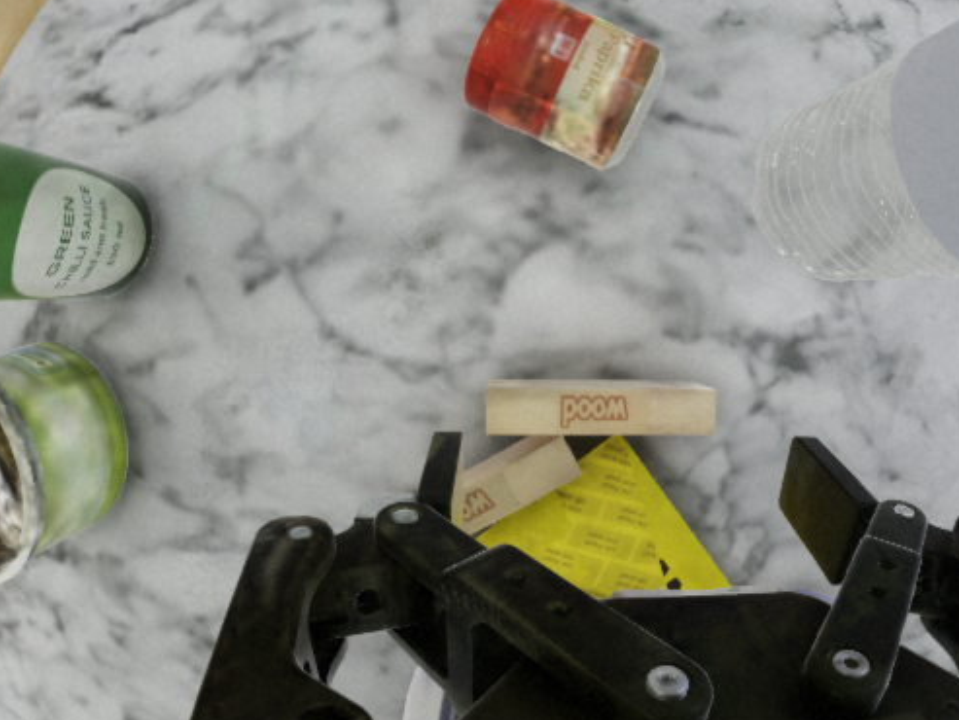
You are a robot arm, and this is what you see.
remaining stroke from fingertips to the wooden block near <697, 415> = 0.030 m
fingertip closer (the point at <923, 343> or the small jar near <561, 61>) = the small jar near <561, 61>
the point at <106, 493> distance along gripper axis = 0.031 m
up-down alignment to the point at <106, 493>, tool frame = 0.037 m down
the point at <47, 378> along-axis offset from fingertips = 0.026 m
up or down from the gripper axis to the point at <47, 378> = up
